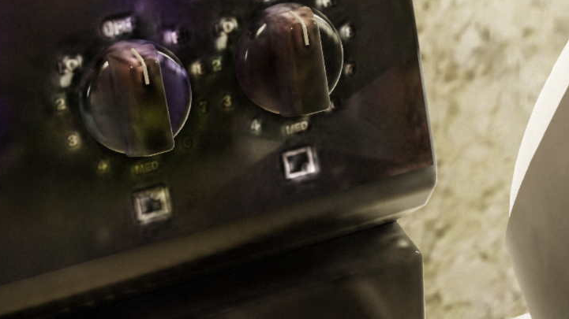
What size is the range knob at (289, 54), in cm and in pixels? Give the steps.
True size: about 5.1 cm
Edges: (271, 111), (306, 5)
Size in pixels = sqrt((306 - 271)^2 + (111 - 5)^2) = 112 px
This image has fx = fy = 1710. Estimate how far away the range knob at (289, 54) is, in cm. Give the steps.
Distance = focal length * true size / size in pixels = 1710 * 5.1 / 112 = 77.9 cm
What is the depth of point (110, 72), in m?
0.74
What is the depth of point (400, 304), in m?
0.87
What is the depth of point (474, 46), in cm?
95.4
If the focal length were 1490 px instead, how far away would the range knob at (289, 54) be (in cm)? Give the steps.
Distance = focal length * true size / size in pixels = 1490 * 5.1 / 112 = 67.8 cm
